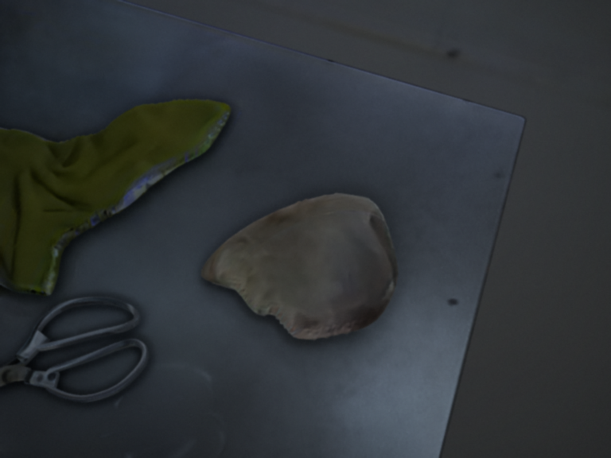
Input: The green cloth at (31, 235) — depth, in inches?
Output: Maybe 31.2 in.
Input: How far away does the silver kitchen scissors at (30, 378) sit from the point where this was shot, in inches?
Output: It's 30.2 in away.
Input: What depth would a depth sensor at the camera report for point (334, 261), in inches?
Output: 30.5 in or so.
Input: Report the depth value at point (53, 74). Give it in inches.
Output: 34.6 in, roughly.
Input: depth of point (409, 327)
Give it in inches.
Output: Roughly 31.6 in from the viewpoint.
